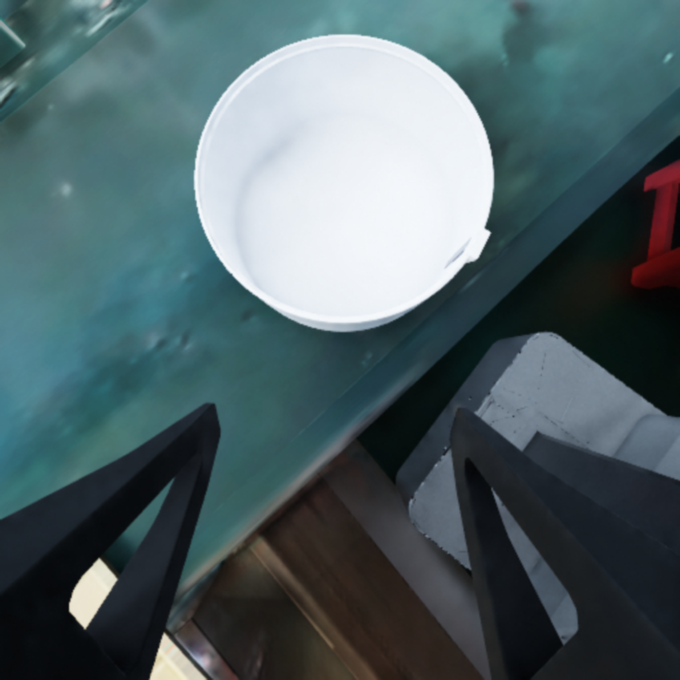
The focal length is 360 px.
What depth does the camera see the white bowl at (284, 189) at in mm? Digits only.
=> 284
What depth does the camera see the red stool at (660, 241) at in mm? Digits only.
=> 955
What depth does the camera see the surface at (146, 553) at in mm? Digits only.
=> 92
What depth does the camera see the surface at (17, 15) at in mm? Digits only.
=> 296
What depth does the camera see the surface at (161, 283) at in mm? Digits only.
=> 282
What depth does the camera see the surface at (226, 141) at in mm? Digits only.
=> 231
In this picture, how far from the camera is the surface at (481, 388) in mm? Digits only.
=> 809
